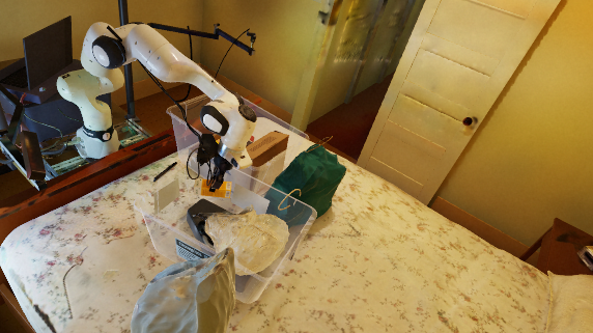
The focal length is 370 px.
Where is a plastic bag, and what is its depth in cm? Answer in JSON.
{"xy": [187, 309], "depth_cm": 97.5}
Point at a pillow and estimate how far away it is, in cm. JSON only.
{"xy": [583, 292], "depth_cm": 147.2}
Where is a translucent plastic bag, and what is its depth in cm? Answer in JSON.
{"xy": [270, 245], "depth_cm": 120.9}
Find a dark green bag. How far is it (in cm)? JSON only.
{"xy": [323, 173], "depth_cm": 145.4}
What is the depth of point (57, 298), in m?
1.16
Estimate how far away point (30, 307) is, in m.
1.15
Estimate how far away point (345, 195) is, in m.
1.79
